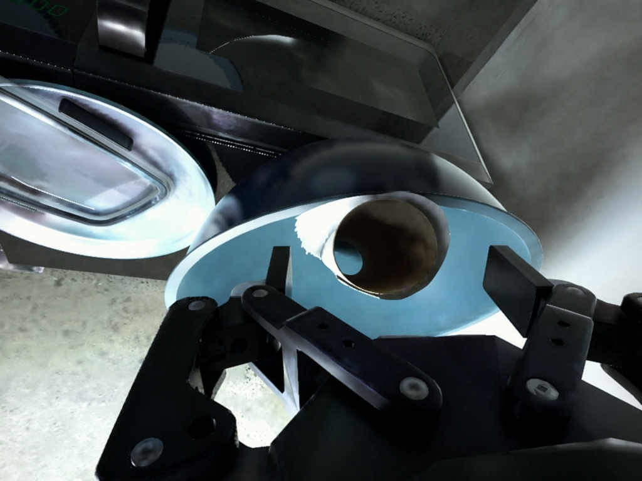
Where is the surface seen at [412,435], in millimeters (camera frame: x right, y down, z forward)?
(17, 37, 70)

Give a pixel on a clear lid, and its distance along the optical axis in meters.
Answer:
(32, 128), 0.269 meters

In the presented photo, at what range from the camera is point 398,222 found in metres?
0.20

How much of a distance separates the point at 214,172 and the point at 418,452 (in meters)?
0.32

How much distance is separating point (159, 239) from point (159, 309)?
0.553ft

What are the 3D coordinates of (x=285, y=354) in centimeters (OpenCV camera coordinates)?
(-0.9, 3.1, 9.8)

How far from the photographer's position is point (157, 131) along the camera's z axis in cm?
27.5

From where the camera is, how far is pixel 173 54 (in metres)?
0.29

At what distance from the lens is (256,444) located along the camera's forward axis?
486 millimetres

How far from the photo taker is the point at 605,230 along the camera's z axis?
0.31m

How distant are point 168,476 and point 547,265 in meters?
0.38

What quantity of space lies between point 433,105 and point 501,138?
0.09 m

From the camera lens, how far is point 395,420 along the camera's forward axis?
0.07 metres

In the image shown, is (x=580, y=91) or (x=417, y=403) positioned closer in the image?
(x=417, y=403)

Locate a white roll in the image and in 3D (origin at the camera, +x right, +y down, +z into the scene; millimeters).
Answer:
(407, 253), at (49, 8, 207)

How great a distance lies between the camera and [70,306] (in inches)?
19.25

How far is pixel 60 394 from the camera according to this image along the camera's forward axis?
436 mm

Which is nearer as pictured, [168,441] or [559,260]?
[168,441]

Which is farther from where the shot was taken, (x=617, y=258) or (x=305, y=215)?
(x=617, y=258)
